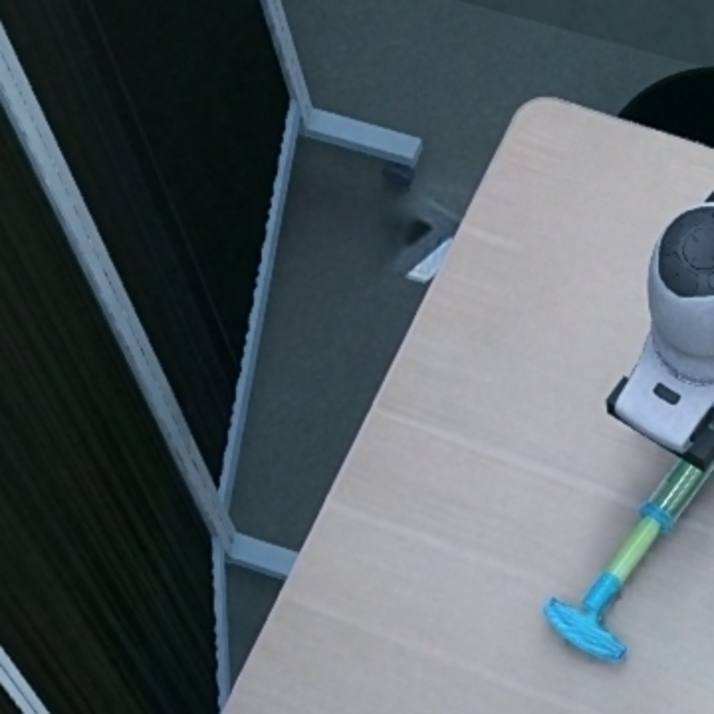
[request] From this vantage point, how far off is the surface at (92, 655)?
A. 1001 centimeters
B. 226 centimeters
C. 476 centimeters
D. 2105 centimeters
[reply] B
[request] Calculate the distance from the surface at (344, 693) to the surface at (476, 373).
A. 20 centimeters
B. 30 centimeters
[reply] B
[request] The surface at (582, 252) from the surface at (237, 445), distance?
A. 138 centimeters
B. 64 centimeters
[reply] B
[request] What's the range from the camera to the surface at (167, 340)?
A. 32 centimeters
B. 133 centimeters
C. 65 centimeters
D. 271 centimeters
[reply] D
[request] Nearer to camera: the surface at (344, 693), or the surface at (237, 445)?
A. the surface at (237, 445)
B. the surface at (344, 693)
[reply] B
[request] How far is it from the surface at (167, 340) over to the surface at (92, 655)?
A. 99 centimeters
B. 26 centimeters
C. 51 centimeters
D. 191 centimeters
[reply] C
